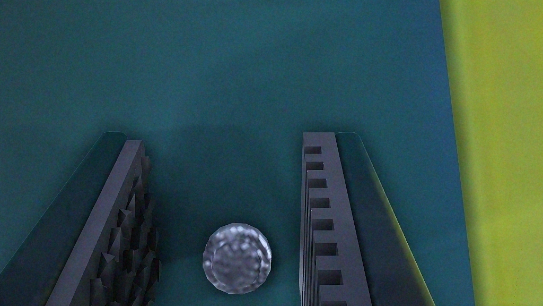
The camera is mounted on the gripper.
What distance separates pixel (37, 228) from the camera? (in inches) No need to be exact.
It's about 2 in away.
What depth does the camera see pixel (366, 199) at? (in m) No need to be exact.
About 0.06 m from the camera.
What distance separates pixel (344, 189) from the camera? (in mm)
Roughly 64 mm from the viewpoint.
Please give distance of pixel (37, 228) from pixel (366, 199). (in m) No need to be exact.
Around 0.03 m.
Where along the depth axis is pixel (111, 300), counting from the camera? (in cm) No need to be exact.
Pixel (111, 300) sits about 6 cm away.
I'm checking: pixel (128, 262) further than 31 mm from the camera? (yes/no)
yes
